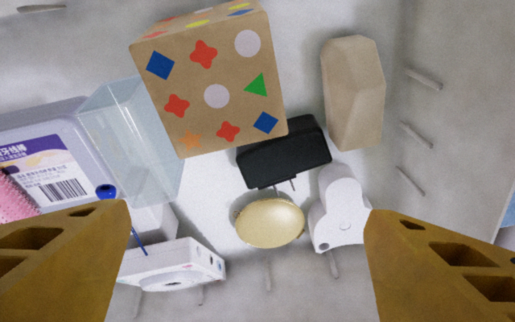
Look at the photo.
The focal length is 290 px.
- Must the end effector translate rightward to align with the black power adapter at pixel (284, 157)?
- yes
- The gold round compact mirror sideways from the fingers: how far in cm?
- 0.5 centimetres to the right
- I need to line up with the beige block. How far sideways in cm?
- 5.0 centimetres to the right
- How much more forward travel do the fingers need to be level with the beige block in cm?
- ~7.5 centimetres
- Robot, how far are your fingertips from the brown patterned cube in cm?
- ~5.9 centimetres
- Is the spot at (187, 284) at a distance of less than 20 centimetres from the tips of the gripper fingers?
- yes
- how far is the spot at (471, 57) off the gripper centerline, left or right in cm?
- 9.9 centimetres to the right
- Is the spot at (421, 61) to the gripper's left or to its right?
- right
